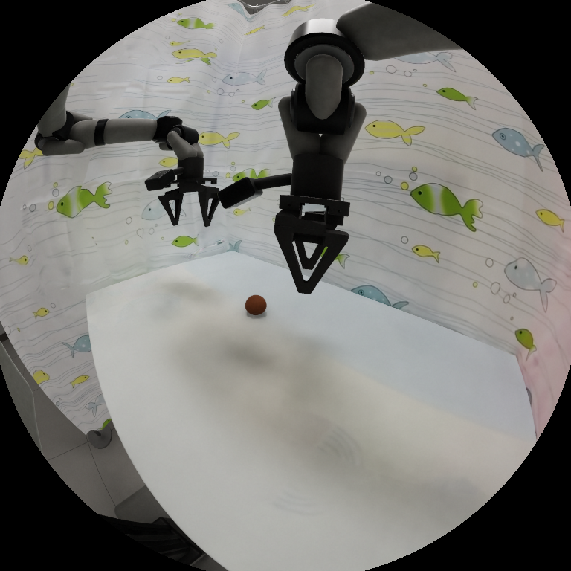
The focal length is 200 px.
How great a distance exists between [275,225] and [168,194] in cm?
33.7

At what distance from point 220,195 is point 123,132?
34.4 centimetres

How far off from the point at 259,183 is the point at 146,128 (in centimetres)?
34.6

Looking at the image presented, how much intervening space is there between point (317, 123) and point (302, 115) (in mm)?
15

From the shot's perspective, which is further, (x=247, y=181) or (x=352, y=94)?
(x=247, y=181)

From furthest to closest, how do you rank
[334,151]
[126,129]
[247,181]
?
[126,129] → [247,181] → [334,151]

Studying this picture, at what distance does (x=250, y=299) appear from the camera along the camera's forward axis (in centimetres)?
37.9

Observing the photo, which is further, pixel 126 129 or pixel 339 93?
pixel 126 129

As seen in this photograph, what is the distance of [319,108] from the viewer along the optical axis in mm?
123

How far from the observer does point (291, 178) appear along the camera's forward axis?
0.199 meters

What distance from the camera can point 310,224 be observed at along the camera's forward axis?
170 millimetres

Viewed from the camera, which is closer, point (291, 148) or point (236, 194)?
point (291, 148)

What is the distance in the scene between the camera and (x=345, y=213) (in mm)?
169

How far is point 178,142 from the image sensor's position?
0.950 ft

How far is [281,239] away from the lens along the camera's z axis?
182 mm

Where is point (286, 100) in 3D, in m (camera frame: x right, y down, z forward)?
(0.001, -0.174, 0.136)

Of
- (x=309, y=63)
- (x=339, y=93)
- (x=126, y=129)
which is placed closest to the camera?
(x=309, y=63)

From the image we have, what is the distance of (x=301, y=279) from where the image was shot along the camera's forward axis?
211 mm

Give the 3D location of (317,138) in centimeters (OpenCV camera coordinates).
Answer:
(3.3, -14.9, 16.9)

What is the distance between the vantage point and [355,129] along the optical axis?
0.149 meters

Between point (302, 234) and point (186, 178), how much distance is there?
0.293 m

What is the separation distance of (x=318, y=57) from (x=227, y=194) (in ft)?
0.543

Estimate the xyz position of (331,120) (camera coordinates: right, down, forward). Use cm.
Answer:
(4.0, -14.5, 13.5)
